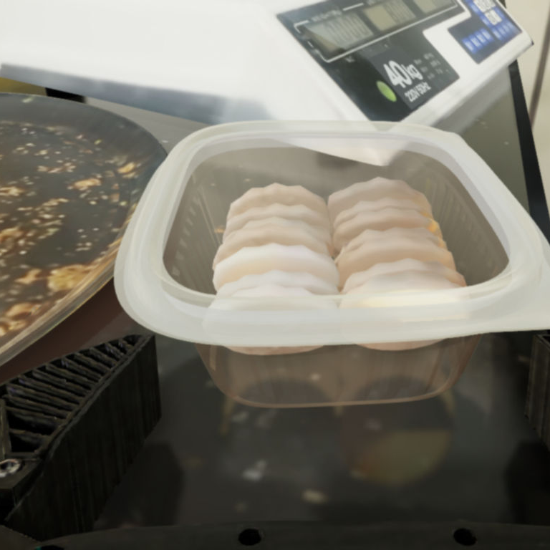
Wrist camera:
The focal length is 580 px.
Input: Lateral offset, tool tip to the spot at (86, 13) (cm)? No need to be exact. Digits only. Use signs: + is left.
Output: 16
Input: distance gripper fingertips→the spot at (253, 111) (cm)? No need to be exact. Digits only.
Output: 20
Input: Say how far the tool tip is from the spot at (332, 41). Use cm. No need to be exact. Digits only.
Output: 22
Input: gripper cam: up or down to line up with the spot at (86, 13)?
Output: up
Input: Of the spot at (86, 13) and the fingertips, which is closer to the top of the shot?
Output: the spot at (86, 13)
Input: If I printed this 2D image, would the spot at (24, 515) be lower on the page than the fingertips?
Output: yes
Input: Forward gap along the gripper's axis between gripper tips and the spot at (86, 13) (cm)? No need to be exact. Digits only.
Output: 23
